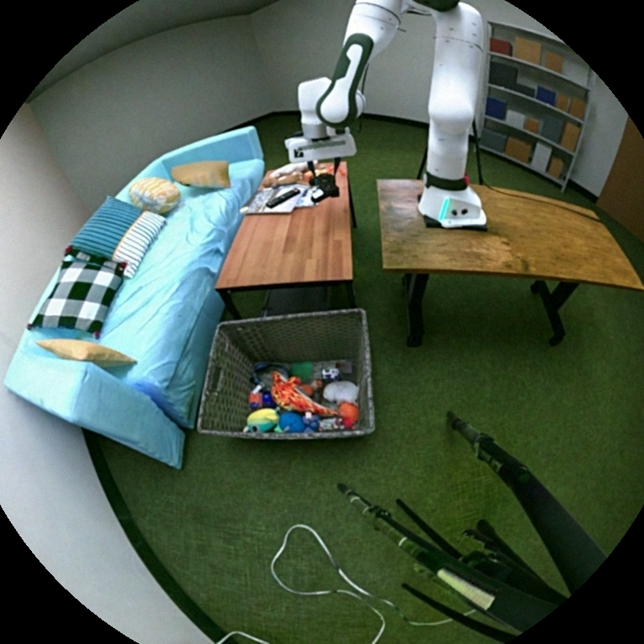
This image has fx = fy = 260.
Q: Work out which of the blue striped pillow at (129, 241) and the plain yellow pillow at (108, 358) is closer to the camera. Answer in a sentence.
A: Of the blue striped pillow at (129, 241) and the plain yellow pillow at (108, 358), the shallower in depth is the plain yellow pillow.
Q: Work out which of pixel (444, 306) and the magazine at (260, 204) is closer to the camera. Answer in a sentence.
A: Of pixel (444, 306) and the magazine at (260, 204), the shallower in depth is the magazine at (260, 204).
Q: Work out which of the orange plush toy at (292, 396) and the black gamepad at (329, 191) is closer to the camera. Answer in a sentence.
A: Of the orange plush toy at (292, 396) and the black gamepad at (329, 191), the shallower in depth is the black gamepad.
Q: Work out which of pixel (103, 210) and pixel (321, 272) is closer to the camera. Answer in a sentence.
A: Of pixel (103, 210) and pixel (321, 272), the shallower in depth is pixel (321, 272).
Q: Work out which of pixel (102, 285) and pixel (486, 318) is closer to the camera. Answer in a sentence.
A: Of pixel (102, 285) and pixel (486, 318), the shallower in depth is pixel (102, 285).
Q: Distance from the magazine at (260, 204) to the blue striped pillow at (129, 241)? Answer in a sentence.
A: Between the blue striped pillow at (129, 241) and the magazine at (260, 204), the distance is 68.5 cm.
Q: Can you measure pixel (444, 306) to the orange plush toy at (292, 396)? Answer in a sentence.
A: Pixel (444, 306) and the orange plush toy at (292, 396) are 83.8 cm apart.
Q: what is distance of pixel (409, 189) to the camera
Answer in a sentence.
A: The estimated depth of pixel (409, 189) from the camera is 80.7 cm.
